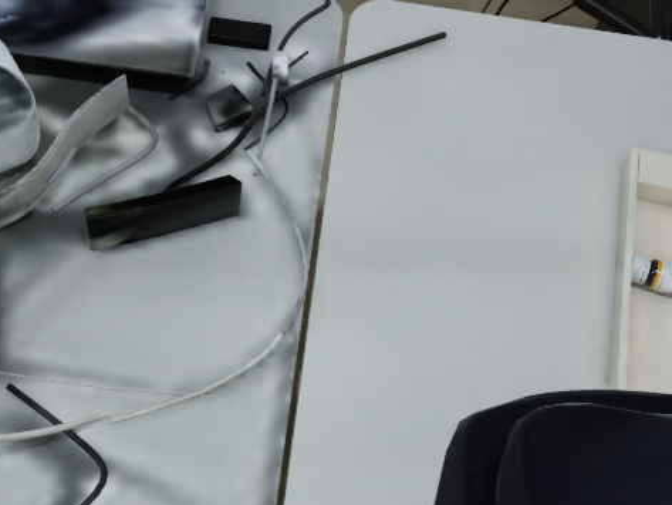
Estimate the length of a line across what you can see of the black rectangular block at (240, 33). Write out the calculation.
True size ≈ 5.7 cm
Opposite edges: (207, 29), (269, 37)
Size in the image = √((269 - 207)² + (37 - 29)²) = 63 px
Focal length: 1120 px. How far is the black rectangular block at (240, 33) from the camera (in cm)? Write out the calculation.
Distance from the camera = focal length · true size / size in the image = 1120 · 5.7 / 63 = 101.3 cm
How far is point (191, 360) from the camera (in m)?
0.859
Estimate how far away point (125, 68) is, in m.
0.965
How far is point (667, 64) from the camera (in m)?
1.044
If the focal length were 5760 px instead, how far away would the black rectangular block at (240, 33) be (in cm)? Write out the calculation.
Distance from the camera = focal length · true size / size in the image = 5760 · 5.7 / 63 = 521.1 cm
